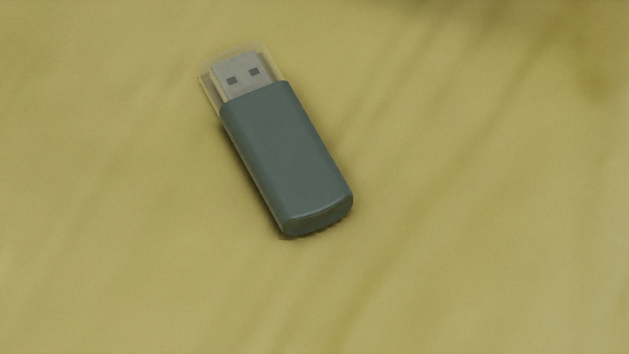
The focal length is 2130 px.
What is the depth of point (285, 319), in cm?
49.3
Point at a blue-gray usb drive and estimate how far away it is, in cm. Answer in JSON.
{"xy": [305, 189], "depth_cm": 50.1}
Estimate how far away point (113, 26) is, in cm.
54.0
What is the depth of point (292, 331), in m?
0.491
